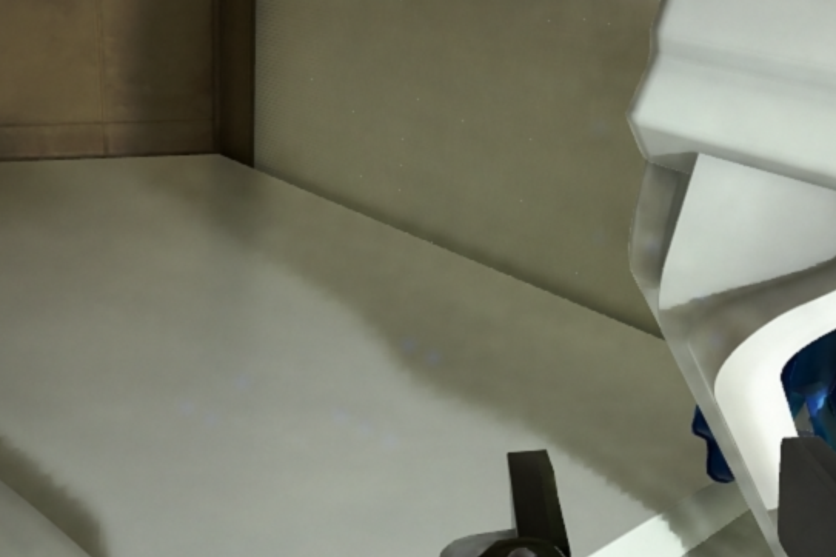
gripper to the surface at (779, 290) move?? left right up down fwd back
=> right: 60 millimetres, then up: 9 millimetres, then forward: 117 millimetres
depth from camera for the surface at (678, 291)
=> 305 millimetres
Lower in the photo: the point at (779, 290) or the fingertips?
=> the fingertips
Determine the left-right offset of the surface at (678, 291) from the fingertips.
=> right: 34 millimetres
